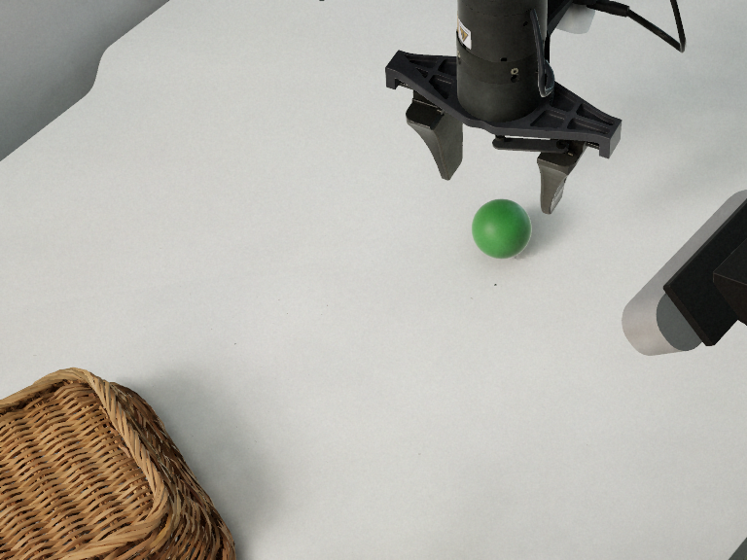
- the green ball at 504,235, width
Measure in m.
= 0.04
